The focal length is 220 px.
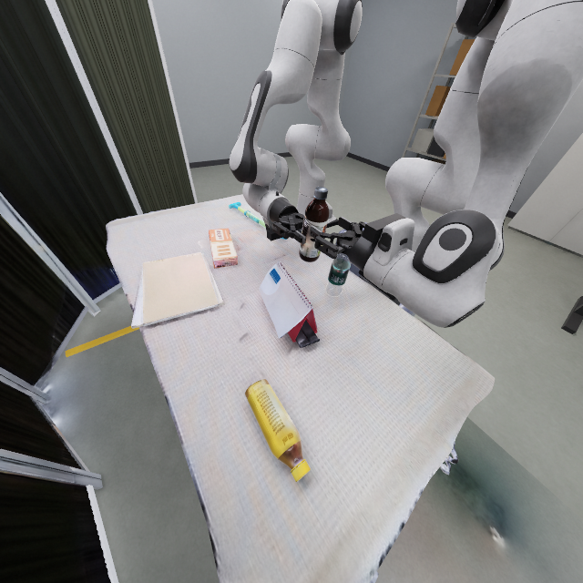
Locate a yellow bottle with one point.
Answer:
(281,435)

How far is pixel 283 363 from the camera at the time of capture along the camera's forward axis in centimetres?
58.6

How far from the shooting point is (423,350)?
0.645m

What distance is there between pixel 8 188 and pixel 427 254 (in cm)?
169.4

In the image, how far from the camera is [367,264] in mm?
425

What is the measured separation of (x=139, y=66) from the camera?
126.5 cm

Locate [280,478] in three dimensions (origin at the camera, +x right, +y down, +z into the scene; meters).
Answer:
(-0.021, 0.351, 0.420)

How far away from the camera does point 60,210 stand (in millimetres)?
1201

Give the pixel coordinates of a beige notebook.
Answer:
(161, 290)

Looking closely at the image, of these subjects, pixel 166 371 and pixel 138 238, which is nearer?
pixel 166 371

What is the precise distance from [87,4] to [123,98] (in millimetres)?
328

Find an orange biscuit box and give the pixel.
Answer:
[228, 254]

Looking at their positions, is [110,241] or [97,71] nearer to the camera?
[110,241]

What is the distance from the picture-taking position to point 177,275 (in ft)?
2.518

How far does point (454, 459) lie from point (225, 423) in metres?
0.482

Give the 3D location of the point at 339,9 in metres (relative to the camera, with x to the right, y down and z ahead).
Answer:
(0.115, -0.676, 0.537)

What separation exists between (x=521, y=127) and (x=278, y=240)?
783 millimetres

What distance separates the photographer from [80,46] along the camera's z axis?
1.042m

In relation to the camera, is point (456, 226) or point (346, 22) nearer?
point (456, 226)

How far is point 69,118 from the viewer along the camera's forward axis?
3.619ft

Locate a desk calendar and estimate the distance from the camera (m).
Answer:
(287,294), 0.617 m
